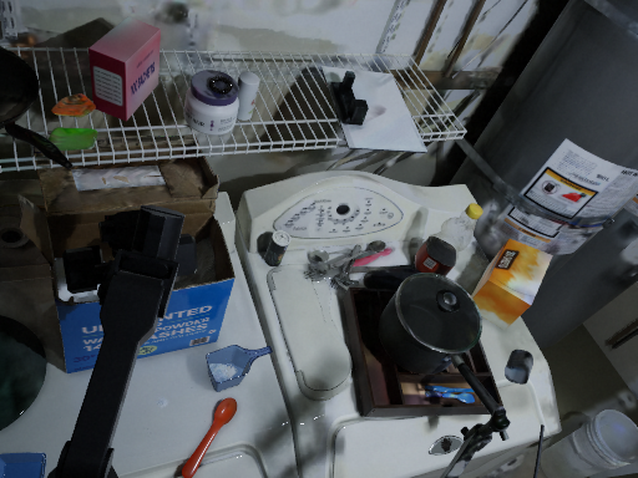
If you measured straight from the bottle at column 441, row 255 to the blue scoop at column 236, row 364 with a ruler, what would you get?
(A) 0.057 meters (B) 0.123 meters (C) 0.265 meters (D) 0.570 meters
(D) 0.570 meters
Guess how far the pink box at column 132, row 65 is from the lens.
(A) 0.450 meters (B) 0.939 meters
(B) 0.939 meters
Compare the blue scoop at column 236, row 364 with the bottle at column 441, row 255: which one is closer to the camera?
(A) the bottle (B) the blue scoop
(B) the blue scoop
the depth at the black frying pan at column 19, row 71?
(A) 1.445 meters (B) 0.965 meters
(B) 0.965 meters
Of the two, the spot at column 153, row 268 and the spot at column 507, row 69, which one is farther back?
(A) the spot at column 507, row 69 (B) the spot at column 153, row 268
(A) the spot at column 507, row 69
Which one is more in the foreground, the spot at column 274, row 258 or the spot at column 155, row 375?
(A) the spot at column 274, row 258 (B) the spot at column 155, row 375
(B) the spot at column 155, row 375
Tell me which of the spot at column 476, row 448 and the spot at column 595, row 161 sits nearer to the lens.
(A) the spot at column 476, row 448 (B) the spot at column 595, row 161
(A) the spot at column 476, row 448
